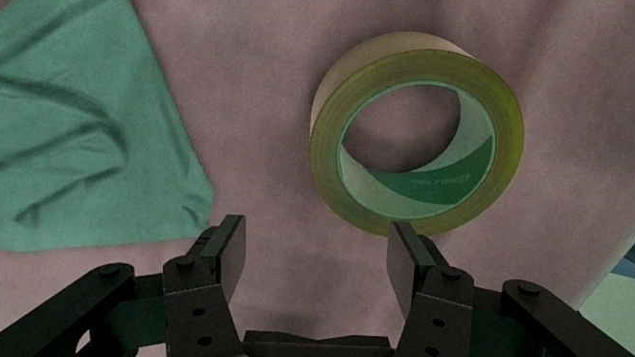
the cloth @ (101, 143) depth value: 228 millimetres
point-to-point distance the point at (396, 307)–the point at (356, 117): 171 millimetres
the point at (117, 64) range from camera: 207 millimetres
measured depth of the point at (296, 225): 278 millimetres
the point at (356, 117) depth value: 233 millimetres
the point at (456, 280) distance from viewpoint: 106 millimetres
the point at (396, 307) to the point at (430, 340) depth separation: 245 millimetres
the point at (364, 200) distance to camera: 212 millimetres
